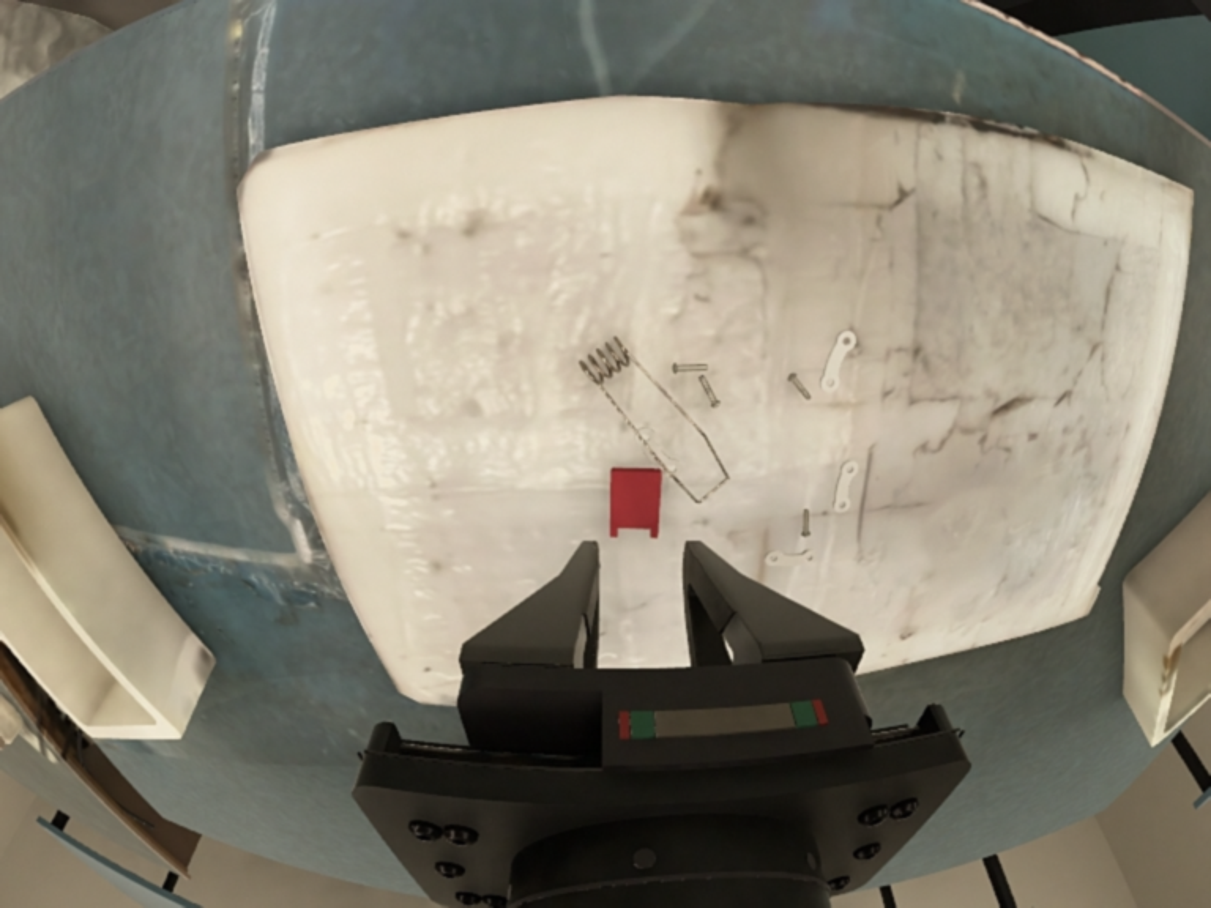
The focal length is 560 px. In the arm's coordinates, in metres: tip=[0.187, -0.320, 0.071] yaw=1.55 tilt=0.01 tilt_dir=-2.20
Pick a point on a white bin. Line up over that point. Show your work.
White bin: at (62, 625)
Where the gripper would land: (638, 517)
Gap right in the image ≈ -0.397 m
Gap up in the image ≈ -0.115 m
Image right, in the arm's axes = (cos(yaw), sin(yaw)) = (cos(1.55), sin(1.55)) = (0.021, 1.000)
Image up, in the arm's axes = (-sin(yaw), cos(yaw)) = (-1.000, 0.021)
Move = gap right × image right + gap up × image up = -0.397 × (0.021, 1.000) + (-0.115) × (-1.000, 0.021) = (0.107, -0.399) m
New position = tip + move = (0.187, -0.320) + (0.107, -0.399) = (0.294, -0.719) m
Distance to move = √(0.107² + (-0.399)²) = 0.413 m
Already lined up (within 0.02 m)? 0.413 ≥ 0.02, so no
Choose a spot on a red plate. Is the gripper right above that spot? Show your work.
Red plate: at (625, 484)
Where the gripper would land: (638, 517)
Gap right in the image ≈ -0.004 m
Gap up in the image ≈ 0.013 m
Image right, in the arm's axes = (cos(yaw), sin(yaw)) = (cos(1.55), sin(1.55)) = (0.021, 1.000)
Image up, in the arm's axes = (-sin(yaw), cos(yaw)) = (-1.000, 0.021)
Move = gap right × image right + gap up × image up = -0.004 × (0.021, 1.000) + 0.013 × (-1.000, 0.021) = (-0.013, -0.004) m
New position = tip + move = (0.187, -0.320) + (-0.013, -0.004) = (0.174, -0.324) m
Distance to move = √((-0.013)² + (-0.004)²) = 0.014 m
Lined up (within 0.02 m)? 0.014 < 0.02, so yes
